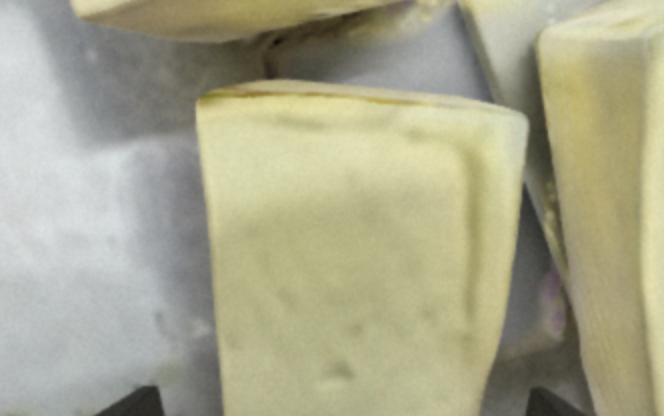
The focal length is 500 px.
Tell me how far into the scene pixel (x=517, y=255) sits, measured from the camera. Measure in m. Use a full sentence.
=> The camera sees pixel (x=517, y=255) at a depth of 0.157 meters.
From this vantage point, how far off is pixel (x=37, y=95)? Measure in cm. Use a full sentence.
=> Measured from the camera, pixel (x=37, y=95) is 15.3 centimeters away.
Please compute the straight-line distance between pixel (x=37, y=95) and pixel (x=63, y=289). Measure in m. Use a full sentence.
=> The vector from pixel (x=37, y=95) to pixel (x=63, y=289) has a length of 0.059 meters.
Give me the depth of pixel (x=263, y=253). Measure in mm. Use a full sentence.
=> The distance from the camera to pixel (x=263, y=253) is 102 millimeters.
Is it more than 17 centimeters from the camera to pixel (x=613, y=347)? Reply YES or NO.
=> NO.
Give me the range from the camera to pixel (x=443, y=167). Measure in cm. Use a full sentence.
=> In camera coordinates, pixel (x=443, y=167) has a depth of 9.5 centimeters.
